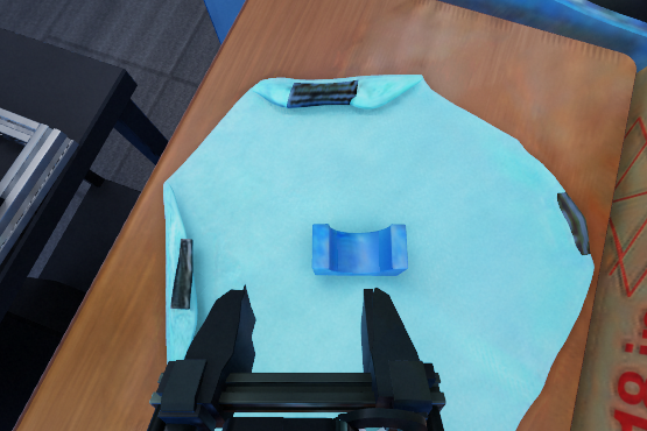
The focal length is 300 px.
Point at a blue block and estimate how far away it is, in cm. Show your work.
Location: (338, 248)
Opposite edges: (312, 249), (406, 249)
Size in the image = 406 - 312 = 94 px
True size ~ 5.9 cm
Distance = focal length * true size / size in the image = 300 * 5.9 / 94 = 18.8 cm
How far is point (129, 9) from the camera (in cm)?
111.7
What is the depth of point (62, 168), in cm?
26.4
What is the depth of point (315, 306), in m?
0.208
